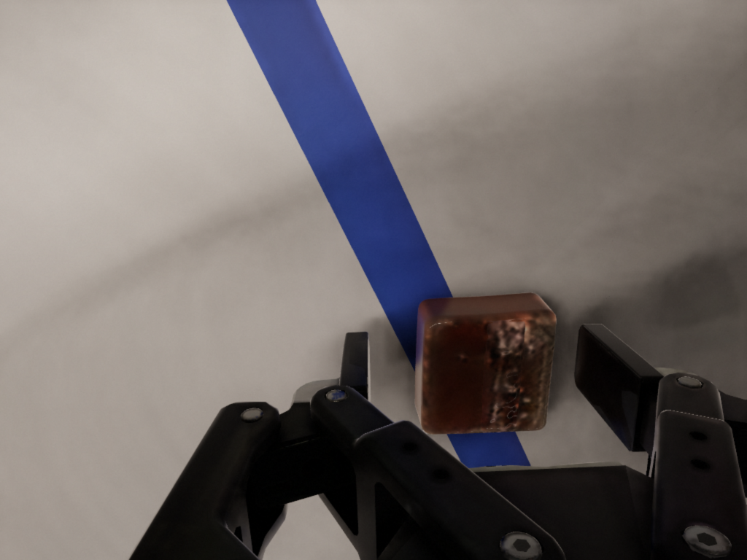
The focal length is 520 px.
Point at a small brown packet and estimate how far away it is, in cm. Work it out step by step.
Location: (475, 344)
Edge pixels: (415, 365), (552, 361)
Apparent size = √((552 − 415)² + (365 − 361)²) = 137 px
Physical size ≈ 4.5 cm
Depth = focal length × physical size / apparent size = 520 × 4.5 / 137 = 17.1 cm
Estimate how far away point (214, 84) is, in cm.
15.9
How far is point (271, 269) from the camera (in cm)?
17.6
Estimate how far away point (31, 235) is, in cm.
17.2
